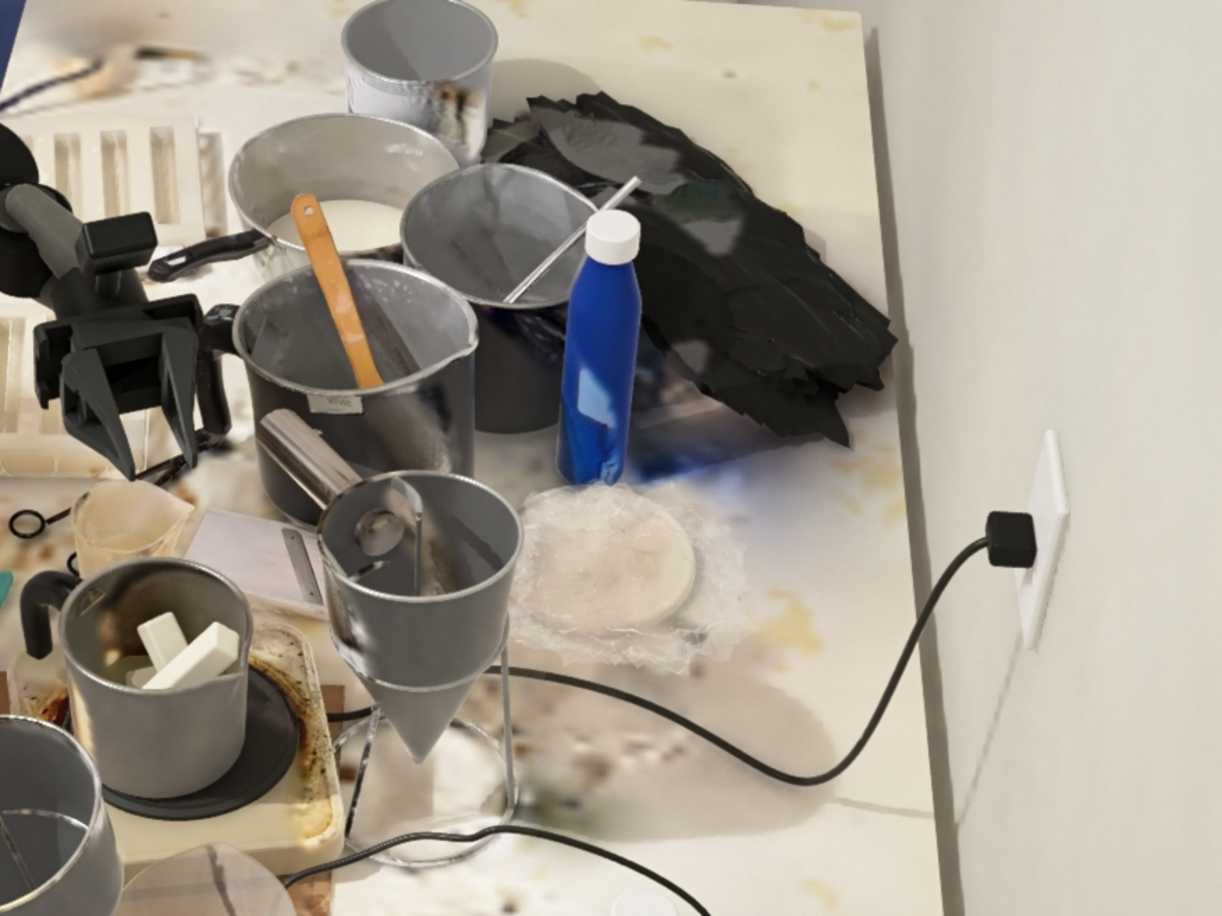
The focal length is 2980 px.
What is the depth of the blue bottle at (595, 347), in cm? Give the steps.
Physical size ≈ 5.2 cm
Edge pixels: (565, 345), (635, 351)
Size in the image = sqrt((635 - 565)^2 + (351 - 345)^2) = 70 px
Depth = focal length * physical size / size in the image = 2980 * 5.2 / 70 = 221.4 cm
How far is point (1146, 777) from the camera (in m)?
1.497
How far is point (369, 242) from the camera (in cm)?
245.0
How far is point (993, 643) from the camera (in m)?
1.956
